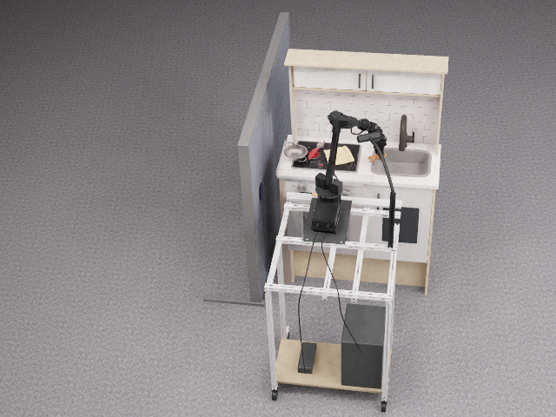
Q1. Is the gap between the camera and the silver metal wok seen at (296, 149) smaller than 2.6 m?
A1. no

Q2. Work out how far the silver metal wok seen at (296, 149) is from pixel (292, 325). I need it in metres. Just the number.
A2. 0.77

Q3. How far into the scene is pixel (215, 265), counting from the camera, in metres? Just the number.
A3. 4.49

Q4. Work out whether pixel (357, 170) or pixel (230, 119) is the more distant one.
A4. pixel (230, 119)

